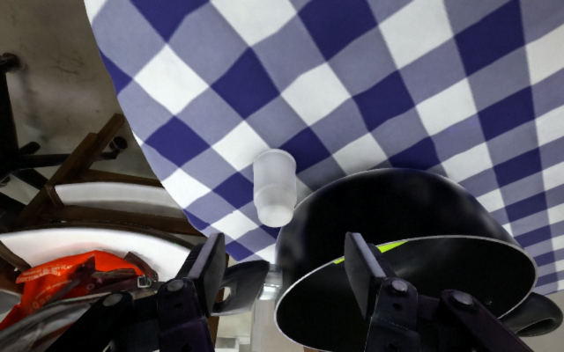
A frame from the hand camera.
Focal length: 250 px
Question: How far does the hand need to go straight ahead to be even with the white container, in centimeters? Format: JSON
Answer: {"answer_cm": 6.5}

Question: How far is it, along the gripper's heading, from the fingertips to pixel (247, 172), in centimeters? Format: JSON
Answer: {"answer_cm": 13.1}

Question: Would you say the end effector should go up or down, in its camera view, to point directly at pixel (177, 134)? Format: JSON
Answer: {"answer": "up"}

Question: Need to align with pixel (316, 26): what's my horizontal and vertical correction, in centimeters? Format: JSON Use signs: + is left and down.
Answer: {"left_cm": -2.4, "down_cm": -12.7}

Question: Could you estimate how far pixel (316, 26) is from the camera, in centimeters? Format: JSON
Answer: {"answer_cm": 18.4}

Question: Say whether pixel (247, 172) is left of the gripper. Format: JSON
Answer: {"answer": true}

Question: Give the depth of pixel (177, 134) relative to the camera. In centimeters, please. Format: JSON
Answer: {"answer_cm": 23.5}

Question: what's the side-to-side gap from the fingers to the white container
In centimeters, please. Format: JSON Positive means left.
Answer: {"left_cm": 0.4}

